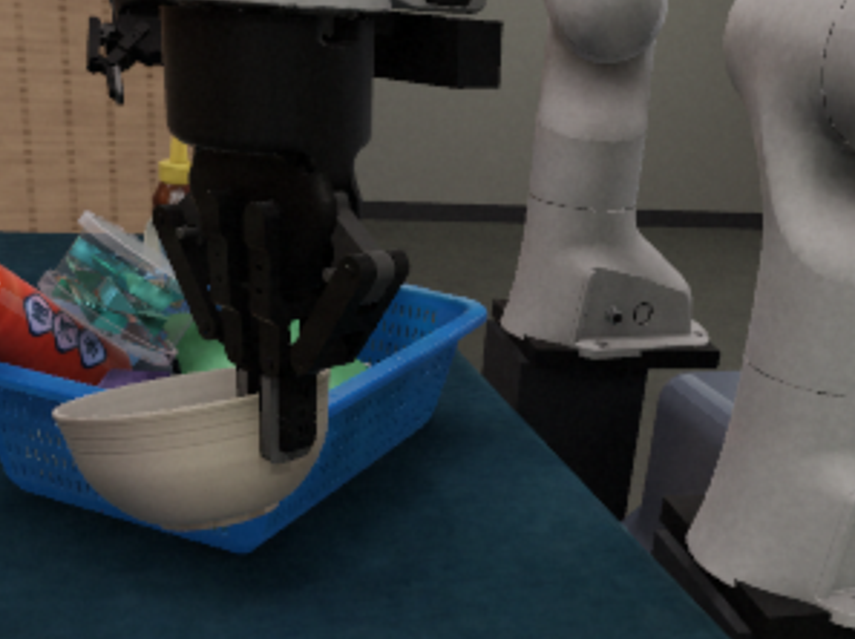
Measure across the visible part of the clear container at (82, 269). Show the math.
Actual size: about 5.0 cm
Opposite edges: (96, 333), (140, 270)
Size in pixels = sqrt((140 - 96)^2 + (333 - 270)^2) = 77 px
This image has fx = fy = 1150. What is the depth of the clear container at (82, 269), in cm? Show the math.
Distance from the camera = focal length * actual size / size in pixels = 1150 * 5.0 / 77 = 74.7 cm
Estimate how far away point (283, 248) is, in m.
0.430
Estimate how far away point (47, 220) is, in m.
1.764
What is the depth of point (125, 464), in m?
0.462
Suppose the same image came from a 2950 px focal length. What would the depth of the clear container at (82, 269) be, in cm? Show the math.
Distance from the camera = focal length * actual size / size in pixels = 2950 * 5.0 / 77 = 191.6 cm
